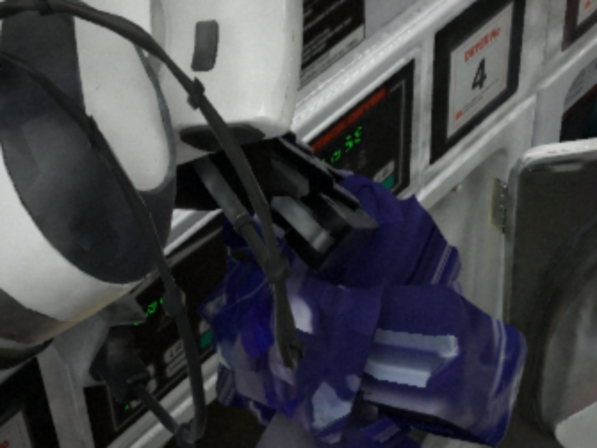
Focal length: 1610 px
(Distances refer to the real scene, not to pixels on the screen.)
- the spot at (227, 88) to the spot at (225, 427) straight line: 49.6 in
- the spot at (225, 427) depth estimate: 72.8 in
- farther target (the spot at (310, 141), the spot at (95, 341)): the spot at (310, 141)
- camera range gap the spot at (234, 115) over the spot at (106, 206): 3.6 in
- estimated depth of the spot at (11, 127): 20.3 in
- d(the spot at (95, 341), the spot at (106, 206)): 5.7 in
- measured depth of the spot at (227, 88): 24.5 in
- straight-line distance the spot at (234, 115) to the spot at (310, 141): 19.7 in
